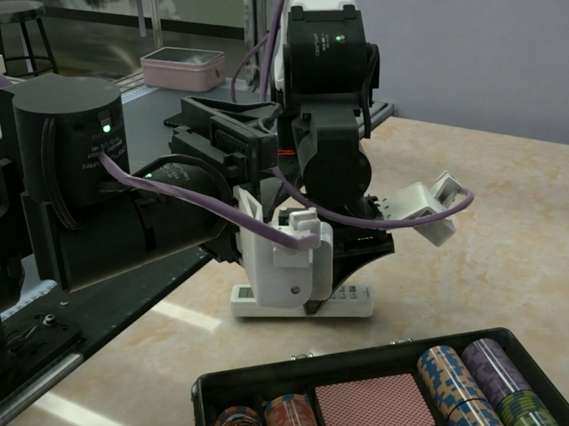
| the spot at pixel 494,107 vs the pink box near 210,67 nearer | spot at pixel 494,107 |
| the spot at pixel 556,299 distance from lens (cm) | 72.7 |
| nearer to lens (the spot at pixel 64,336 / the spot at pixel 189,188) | spot at pixel 189,188 |
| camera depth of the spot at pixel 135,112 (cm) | 129.3 |
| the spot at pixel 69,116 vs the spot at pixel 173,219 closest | spot at pixel 69,116 |
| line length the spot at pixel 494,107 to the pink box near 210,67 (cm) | 57.8 |
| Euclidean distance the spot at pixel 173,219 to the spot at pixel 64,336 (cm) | 31.5 |
